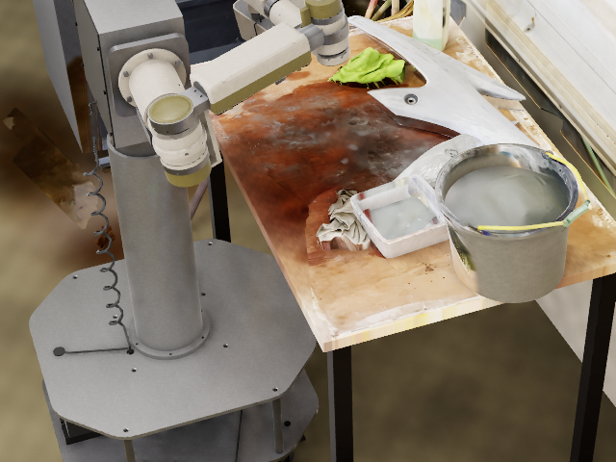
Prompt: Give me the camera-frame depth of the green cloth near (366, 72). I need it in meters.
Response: roughly 3.52 meters

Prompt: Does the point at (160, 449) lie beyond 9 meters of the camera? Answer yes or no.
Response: no

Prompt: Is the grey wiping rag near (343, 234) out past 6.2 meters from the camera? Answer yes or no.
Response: no

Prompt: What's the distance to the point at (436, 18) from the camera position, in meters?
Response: roughly 3.57 meters

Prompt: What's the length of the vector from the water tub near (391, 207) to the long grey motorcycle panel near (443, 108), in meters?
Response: roughly 0.34 meters

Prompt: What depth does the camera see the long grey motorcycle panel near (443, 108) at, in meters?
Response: roughly 3.37 meters

